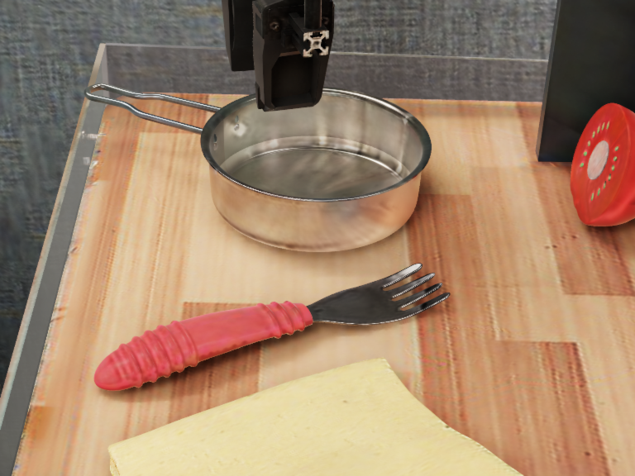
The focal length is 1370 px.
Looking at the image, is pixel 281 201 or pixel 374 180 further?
pixel 374 180

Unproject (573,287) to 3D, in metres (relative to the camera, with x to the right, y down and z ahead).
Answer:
(0.104, 0.020, 0.553)

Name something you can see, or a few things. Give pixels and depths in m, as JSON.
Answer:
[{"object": "fork", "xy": [241, 331], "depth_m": 0.501}, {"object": "silver pot", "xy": [295, 199], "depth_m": 0.547}]

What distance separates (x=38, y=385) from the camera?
49.3cm

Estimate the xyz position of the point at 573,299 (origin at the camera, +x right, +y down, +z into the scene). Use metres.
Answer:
(0.102, 0.025, 0.546)

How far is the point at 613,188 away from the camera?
0.569 metres

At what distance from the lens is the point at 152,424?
0.477m

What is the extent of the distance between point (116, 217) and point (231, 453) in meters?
0.167

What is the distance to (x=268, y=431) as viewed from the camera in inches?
18.22

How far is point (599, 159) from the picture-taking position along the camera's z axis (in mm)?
588

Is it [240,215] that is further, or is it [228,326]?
[240,215]

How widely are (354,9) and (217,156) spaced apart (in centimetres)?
16.3

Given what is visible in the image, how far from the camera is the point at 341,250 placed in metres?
0.571

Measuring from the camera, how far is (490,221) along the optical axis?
593mm

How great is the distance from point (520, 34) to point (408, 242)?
0.208 metres

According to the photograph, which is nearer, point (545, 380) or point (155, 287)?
point (545, 380)

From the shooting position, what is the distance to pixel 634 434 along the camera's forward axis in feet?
1.572

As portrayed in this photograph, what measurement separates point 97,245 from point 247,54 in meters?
0.104
